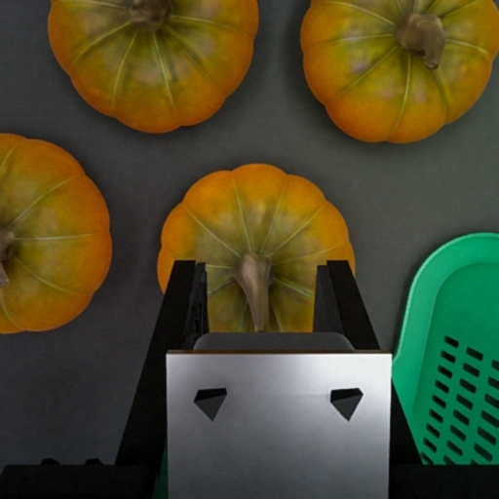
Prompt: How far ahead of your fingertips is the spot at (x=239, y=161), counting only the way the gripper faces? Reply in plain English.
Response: 9.8cm ahead.

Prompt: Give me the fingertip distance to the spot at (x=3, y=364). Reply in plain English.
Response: The spot at (x=3, y=364) is 15.9cm away.

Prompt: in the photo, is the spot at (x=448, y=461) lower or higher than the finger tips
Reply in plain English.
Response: In the photo, the spot at (x=448, y=461) appears lower than the finger tips.

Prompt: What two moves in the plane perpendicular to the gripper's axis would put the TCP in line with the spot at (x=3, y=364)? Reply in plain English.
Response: You'd move 12.3cm left and 8.0cm down.

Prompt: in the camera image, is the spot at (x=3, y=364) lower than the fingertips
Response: Yes.

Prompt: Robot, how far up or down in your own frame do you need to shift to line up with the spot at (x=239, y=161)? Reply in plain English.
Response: A correction of 1.0cm up.

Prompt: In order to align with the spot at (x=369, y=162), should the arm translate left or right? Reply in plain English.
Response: Going by the photo, right.

